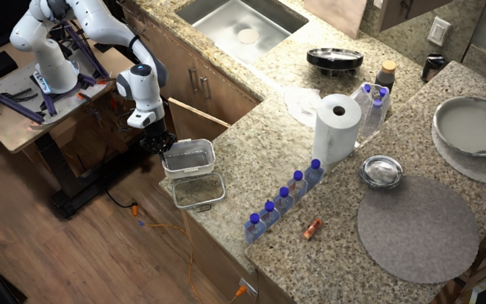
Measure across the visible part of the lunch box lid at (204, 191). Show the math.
Actual size: about 18.9 cm
Edge pixels: (173, 198), (224, 188)
Size in the image = sqrt((224 - 173)^2 + (198 - 188)^2) = 52 px
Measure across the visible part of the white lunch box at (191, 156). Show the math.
Actual size: about 19.0 cm
Edge pixels: (162, 161), (214, 153)
Size in the image = sqrt((214 - 162)^2 + (161 - 153)^2) = 53 px
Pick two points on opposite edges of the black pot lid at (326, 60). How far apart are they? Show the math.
Actual size: about 22.4 cm
Edge pixels: (306, 58), (360, 65)
Size in the image = sqrt((360 - 306)^2 + (65 - 58)^2) = 54 px
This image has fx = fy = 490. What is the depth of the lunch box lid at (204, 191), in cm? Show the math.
Depth = focal length * actual size / size in the image = 490 * 18.9 / 52 = 178.1 cm
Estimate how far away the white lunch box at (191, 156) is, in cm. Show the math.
Depth = focal length * actual size / size in the image = 490 * 19.0 / 53 = 175.7 cm
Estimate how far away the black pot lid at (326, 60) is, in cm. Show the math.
Depth = focal length * actual size / size in the image = 490 * 22.4 / 54 = 203.3 cm
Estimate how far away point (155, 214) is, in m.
2.729
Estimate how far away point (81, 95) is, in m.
2.239
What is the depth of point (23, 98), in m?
2.257
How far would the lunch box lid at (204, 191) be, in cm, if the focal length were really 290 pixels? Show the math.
Depth = focal length * actual size / size in the image = 290 * 18.9 / 52 = 105.4 cm
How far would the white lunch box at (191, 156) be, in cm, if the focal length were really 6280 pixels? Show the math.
Depth = focal length * actual size / size in the image = 6280 * 19.0 / 53 = 2251.3 cm
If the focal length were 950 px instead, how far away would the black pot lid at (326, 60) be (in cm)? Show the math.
Depth = focal length * actual size / size in the image = 950 * 22.4 / 54 = 394.1 cm
